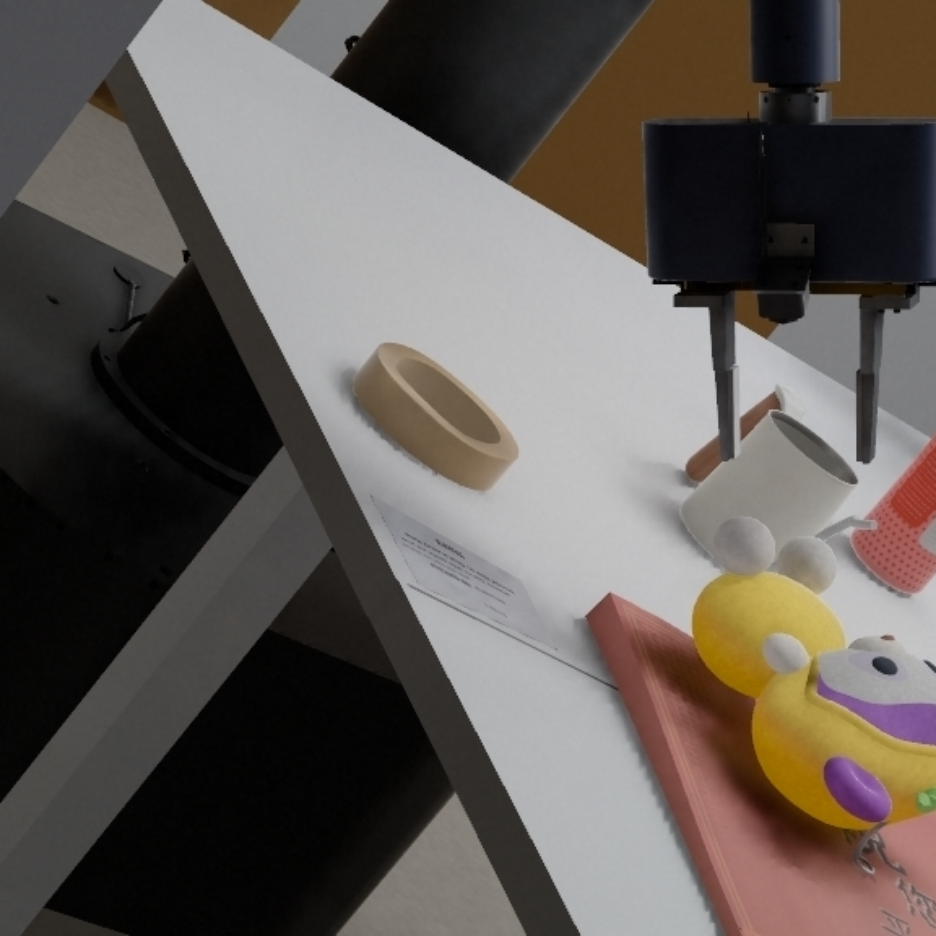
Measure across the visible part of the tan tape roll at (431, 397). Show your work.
Real size ≈ 9.9 cm
Opposite edges: (365, 360), (503, 473)
Size in the image = sqrt((503 - 365)^2 + (473 - 360)^2) = 178 px
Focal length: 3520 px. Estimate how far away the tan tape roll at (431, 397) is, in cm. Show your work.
Distance = focal length * real size / size in the image = 3520 * 9.9 / 178 = 195.8 cm
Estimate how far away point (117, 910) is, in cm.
265.2
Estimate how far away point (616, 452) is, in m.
2.219
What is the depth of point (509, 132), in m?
2.650
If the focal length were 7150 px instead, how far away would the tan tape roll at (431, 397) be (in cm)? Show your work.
Distance = focal length * real size / size in the image = 7150 * 9.9 / 178 = 397.7 cm
